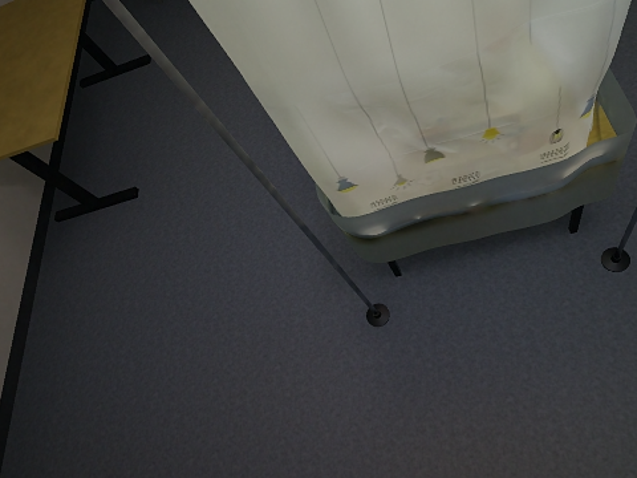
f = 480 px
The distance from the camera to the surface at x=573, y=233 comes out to 7 feet.
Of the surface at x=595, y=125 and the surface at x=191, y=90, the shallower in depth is the surface at x=191, y=90.
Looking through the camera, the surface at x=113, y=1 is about 3 feet away.
